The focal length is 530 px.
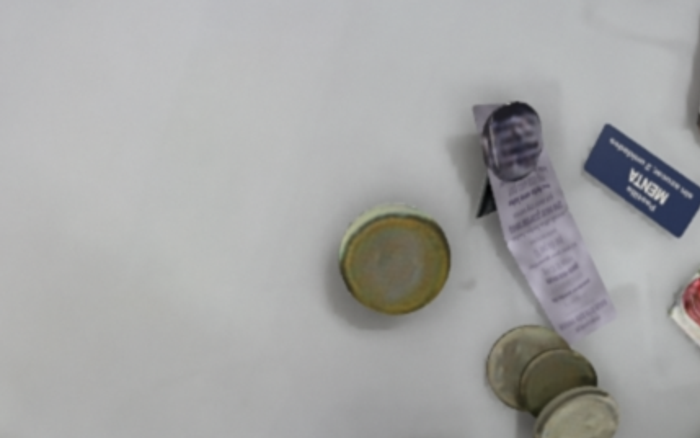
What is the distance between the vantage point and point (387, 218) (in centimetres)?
12.6

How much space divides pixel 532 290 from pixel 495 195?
1.06 inches

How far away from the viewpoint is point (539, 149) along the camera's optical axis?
0.419 ft

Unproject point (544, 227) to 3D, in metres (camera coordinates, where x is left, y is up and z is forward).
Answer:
(-0.049, -0.002, 0.132)

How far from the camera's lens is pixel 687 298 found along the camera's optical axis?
129mm

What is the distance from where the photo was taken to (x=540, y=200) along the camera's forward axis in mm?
131

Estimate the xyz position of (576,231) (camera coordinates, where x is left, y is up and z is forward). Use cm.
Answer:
(-5.8, -0.3, 13.3)

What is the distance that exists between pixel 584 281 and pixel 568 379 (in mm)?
26

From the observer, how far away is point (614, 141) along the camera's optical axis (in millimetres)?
132

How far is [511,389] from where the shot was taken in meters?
0.135

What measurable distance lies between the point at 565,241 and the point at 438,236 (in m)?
0.035

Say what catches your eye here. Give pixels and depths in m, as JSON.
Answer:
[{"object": "purple blister strip", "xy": [576, 277], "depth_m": 0.133}, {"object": "silver coin", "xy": [593, 412], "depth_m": 0.129}]

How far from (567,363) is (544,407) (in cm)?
1.3

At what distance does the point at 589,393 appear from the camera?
0.127 meters

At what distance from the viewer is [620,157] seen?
0.132 meters
